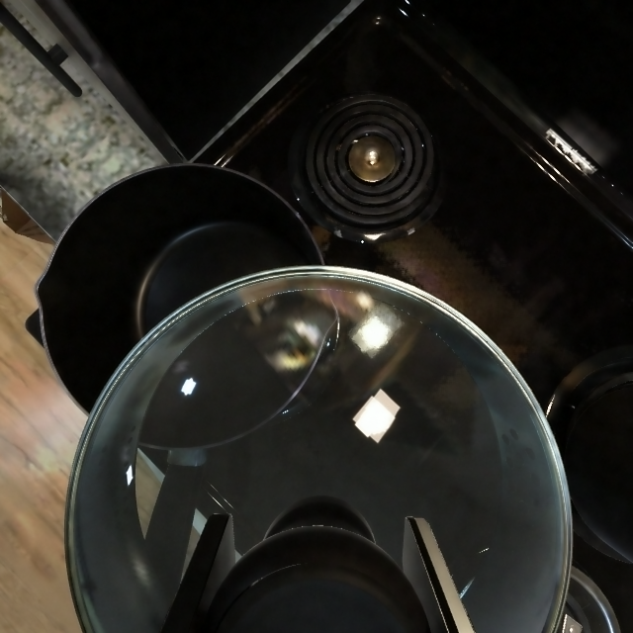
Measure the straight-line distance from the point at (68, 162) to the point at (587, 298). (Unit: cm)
roughly 68.3 cm

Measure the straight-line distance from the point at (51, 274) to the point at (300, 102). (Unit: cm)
roughly 30.5 cm

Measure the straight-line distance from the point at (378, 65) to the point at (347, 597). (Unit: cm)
roughly 44.3 cm

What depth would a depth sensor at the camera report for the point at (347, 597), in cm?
roughly 5.2 cm

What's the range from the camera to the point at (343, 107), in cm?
roughly 28.6 cm

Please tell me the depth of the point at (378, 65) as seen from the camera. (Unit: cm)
roughly 30.2 cm

